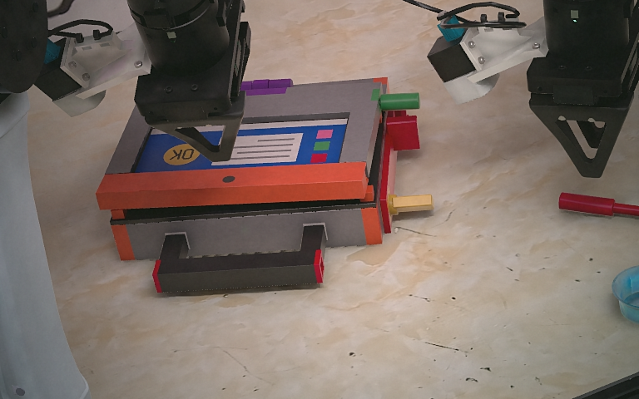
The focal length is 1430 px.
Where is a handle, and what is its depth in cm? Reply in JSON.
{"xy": [269, 267], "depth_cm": 106.0}
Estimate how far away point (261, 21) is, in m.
1.44
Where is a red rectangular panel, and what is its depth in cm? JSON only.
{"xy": [407, 135], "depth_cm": 116.8}
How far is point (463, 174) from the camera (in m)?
1.17
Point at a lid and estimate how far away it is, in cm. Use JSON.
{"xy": [262, 105], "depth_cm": 117.7}
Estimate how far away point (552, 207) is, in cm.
111.1
